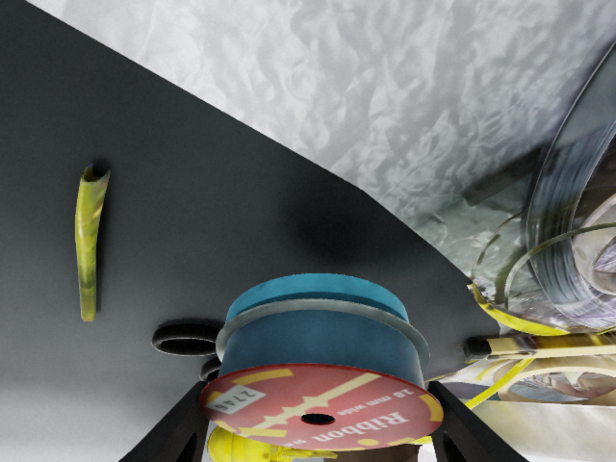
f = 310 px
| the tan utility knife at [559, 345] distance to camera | 21.2 cm. |
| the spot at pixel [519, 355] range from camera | 21.6 cm. |
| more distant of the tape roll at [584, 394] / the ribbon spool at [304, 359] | The tape roll. |
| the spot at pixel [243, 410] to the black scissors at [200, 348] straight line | 12.8 cm. |
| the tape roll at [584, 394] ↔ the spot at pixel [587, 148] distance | 27.5 cm. |
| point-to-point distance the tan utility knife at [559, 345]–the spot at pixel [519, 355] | 2.7 cm. |
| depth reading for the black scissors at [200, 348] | 21.3 cm. |
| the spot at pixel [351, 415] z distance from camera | 9.6 cm. |
